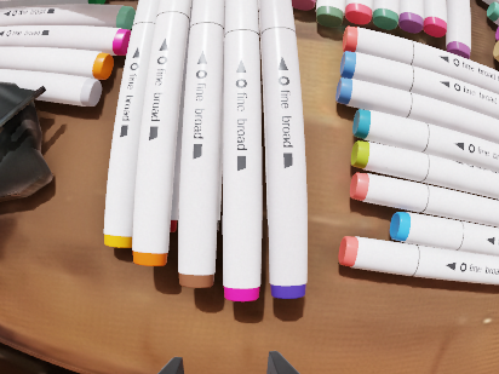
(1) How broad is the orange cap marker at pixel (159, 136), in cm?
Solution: Approximately 1.5 cm
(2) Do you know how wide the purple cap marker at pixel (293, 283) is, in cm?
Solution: Approximately 1.5 cm
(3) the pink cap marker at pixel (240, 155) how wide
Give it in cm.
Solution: Approximately 1.5 cm
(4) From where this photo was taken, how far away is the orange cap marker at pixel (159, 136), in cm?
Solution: Approximately 13.3 cm
